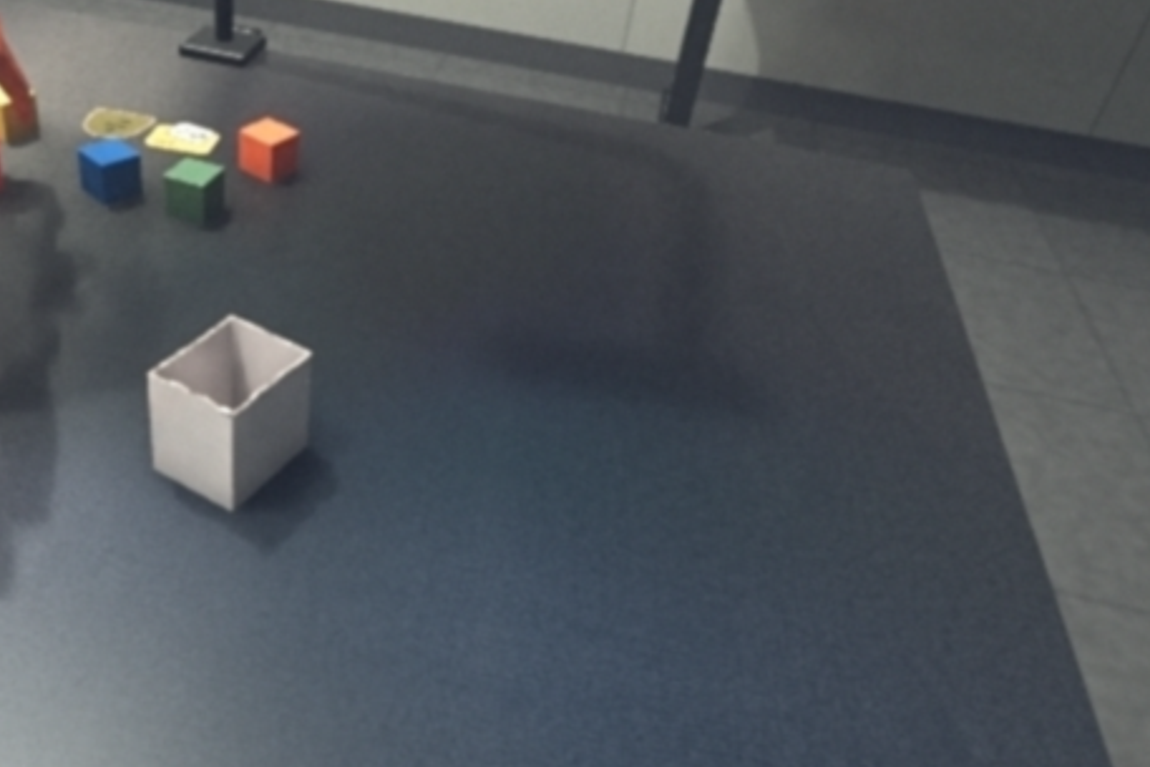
Would the blue cube at pixel <99, 179> go between two walls 0.8 inches apart?
A. Yes
B. No
-> B
If you measured from the camera, would the white open box at pixel <210, 441> or the green cube at pixel <197, 197> be closer?
A. the white open box
B. the green cube
-> A
